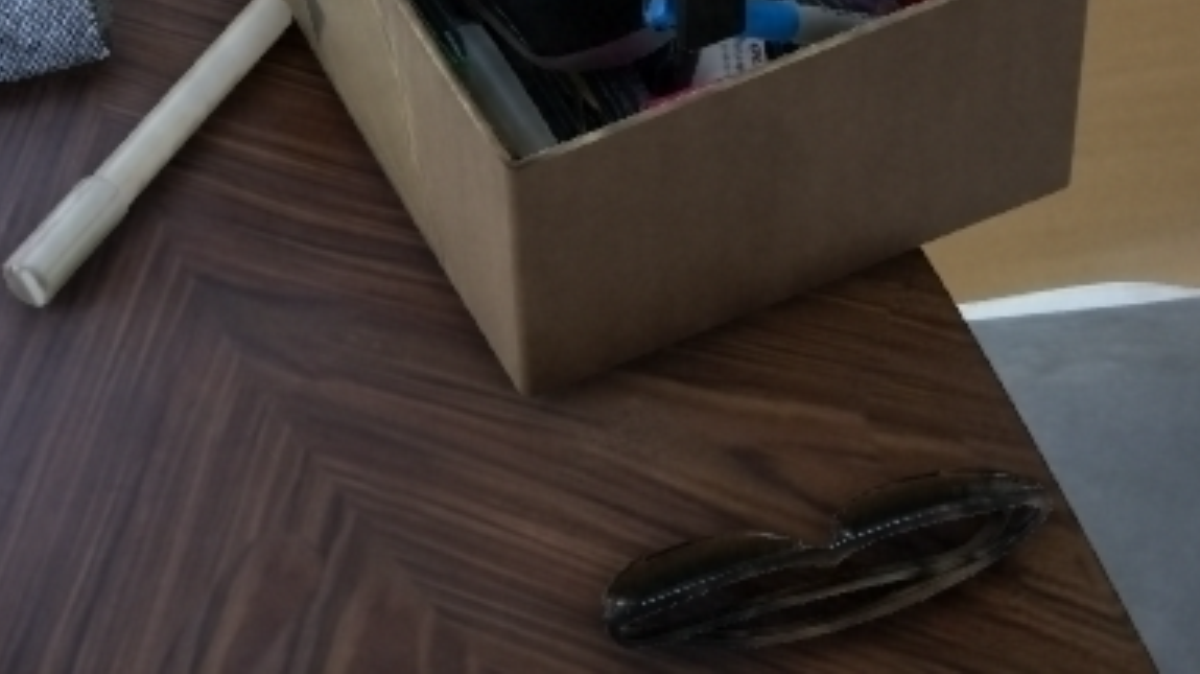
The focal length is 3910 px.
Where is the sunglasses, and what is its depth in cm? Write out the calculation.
Location: (863, 525)
Edges: (607, 630), (1049, 502)
Size in pixels = √((1049 − 607)² + (630 − 502)²) = 460 px
True size ≈ 13.7 cm
Distance from the camera = focal length × true size / size in pixels = 3910 × 13.7 / 460 = 116.5 cm
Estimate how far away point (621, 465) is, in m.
1.19
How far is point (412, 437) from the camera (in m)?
1.20
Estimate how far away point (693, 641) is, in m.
1.13
